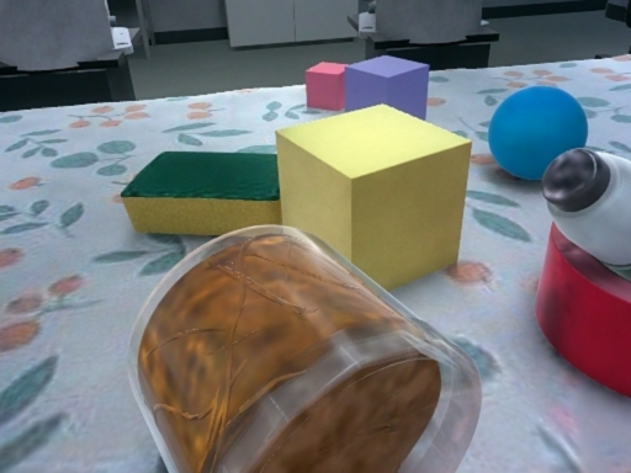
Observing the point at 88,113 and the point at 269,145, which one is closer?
the point at 269,145

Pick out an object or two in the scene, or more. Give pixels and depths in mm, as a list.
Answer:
- blue ball [542,125]: 341 mm
- clear jar [222,319]: 140 mm

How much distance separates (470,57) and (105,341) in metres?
0.64

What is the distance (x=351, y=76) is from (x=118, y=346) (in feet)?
0.99

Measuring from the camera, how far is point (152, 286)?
28.7 cm

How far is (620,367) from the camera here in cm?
20.9

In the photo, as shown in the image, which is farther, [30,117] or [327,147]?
[30,117]

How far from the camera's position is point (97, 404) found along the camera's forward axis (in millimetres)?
222

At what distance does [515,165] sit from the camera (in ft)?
1.18

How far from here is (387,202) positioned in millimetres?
248

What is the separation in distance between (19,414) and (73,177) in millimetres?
229

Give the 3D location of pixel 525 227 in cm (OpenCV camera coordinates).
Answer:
(12.5, -0.6, 32.6)

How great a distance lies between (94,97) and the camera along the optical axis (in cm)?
69.7

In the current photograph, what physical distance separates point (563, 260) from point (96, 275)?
233mm

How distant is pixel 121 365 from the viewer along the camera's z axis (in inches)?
9.43

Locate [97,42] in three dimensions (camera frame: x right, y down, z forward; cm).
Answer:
(-27.8, -24.8, 69.8)

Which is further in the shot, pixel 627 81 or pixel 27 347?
pixel 627 81

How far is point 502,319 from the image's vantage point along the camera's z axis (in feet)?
0.84
